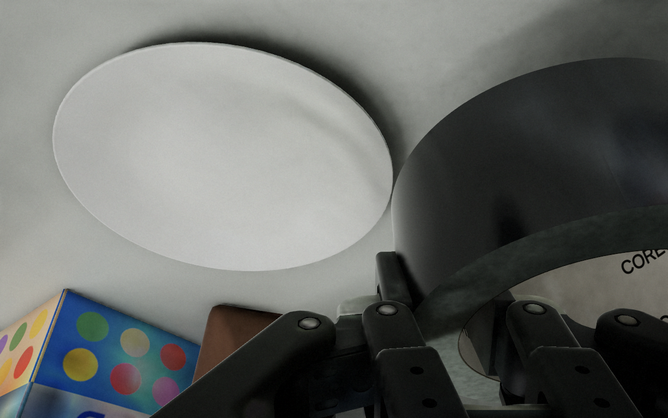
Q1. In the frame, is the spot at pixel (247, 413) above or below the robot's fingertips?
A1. The spot at pixel (247, 413) appears below the robot's fingertips in the frame.

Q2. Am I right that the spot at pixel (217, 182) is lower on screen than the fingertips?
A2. No.

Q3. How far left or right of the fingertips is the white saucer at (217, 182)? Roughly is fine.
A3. Something like 3 inches left.

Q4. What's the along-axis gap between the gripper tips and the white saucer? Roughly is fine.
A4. Roughly 3 inches ahead of the tips.

